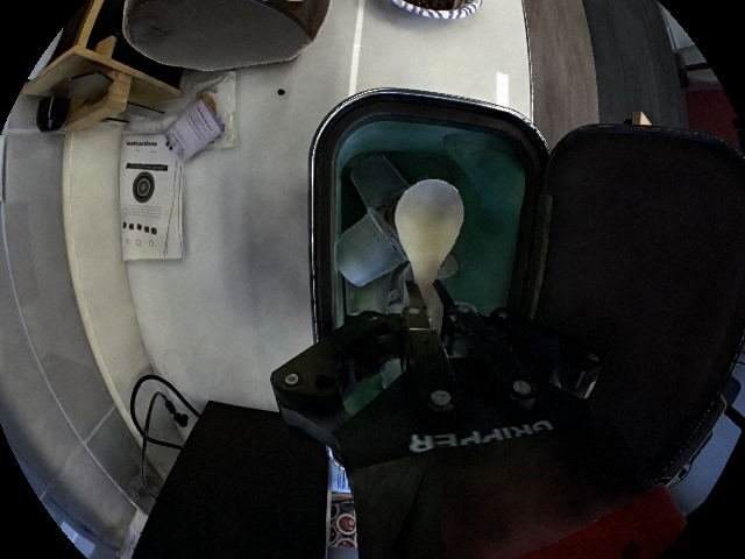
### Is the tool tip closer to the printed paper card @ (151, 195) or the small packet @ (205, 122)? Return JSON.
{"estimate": "small packet"}

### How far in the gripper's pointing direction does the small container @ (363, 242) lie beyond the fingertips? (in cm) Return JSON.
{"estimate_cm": 3.4}

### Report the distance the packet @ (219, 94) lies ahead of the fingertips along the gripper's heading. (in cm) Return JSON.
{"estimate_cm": 17.1}

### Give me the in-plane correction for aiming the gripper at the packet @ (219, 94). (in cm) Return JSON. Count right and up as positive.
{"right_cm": -22.0, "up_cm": 19.3}

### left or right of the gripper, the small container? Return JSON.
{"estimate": "left"}

